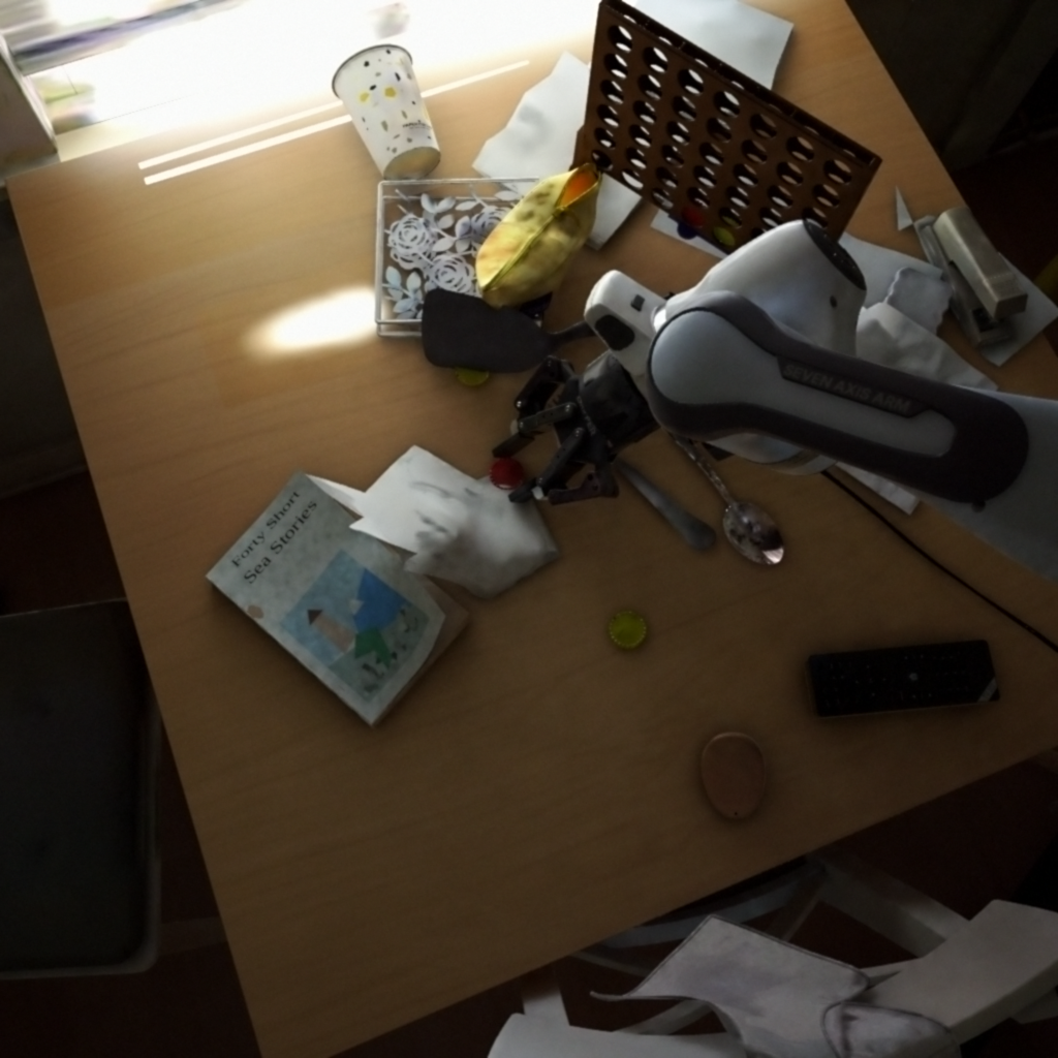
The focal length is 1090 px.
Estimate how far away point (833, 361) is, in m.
0.655
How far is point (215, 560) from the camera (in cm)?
97.9
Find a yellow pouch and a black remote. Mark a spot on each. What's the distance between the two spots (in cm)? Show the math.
Yellow pouch: pixel (536, 275), depth: about 98.4 cm
Black remote: pixel (908, 670), depth: about 93.7 cm
Gap across the image: about 47.4 cm
Depth gap = 98.4 - 93.7 = 4.7 cm
Total distance = sqrt(gap across the image^2 + depth gap^2) = sqrt(47.4^2 + 4.7^2) = 47.6 cm
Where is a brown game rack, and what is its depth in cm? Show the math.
Pixel: (768, 174)
Edge pixels: (589, 82), (845, 230)
Span in the image = sqrt((845 - 589)^2 + (230 - 82)^2) = 296 px
Real span: about 25.9 cm
Distance = focal length * real span / span in the image = 1090 * 25.9 / 296 = 95.4 cm
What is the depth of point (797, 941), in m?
1.591
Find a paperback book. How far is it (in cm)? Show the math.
Pixel: (310, 565)
Edge pixels: (252, 525), (423, 672)
Span in the image = sqrt((423 - 252)^2 + (672 - 525)^2) = 225 px
Real span: about 20.3 cm
Distance = focal length * real span / span in the image = 1090 * 20.3 / 225 = 98.3 cm
